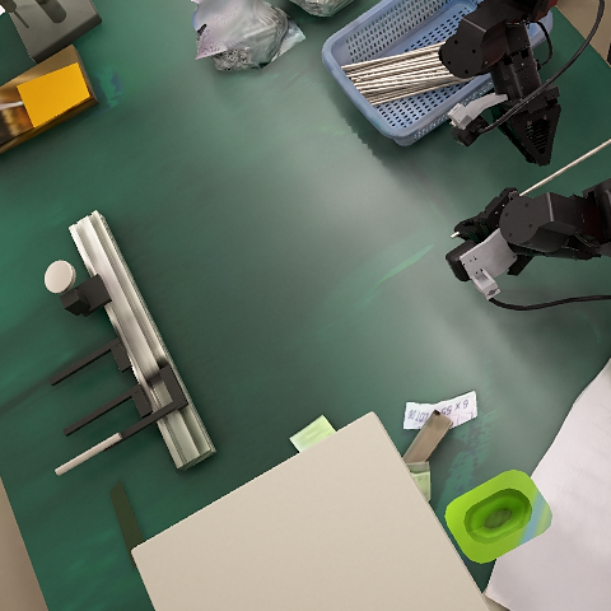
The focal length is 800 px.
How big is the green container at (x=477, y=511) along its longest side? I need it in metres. Around 0.1 m.
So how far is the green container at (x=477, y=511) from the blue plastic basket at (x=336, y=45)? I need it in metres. Around 0.8 m.
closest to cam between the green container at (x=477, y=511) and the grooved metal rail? The green container.
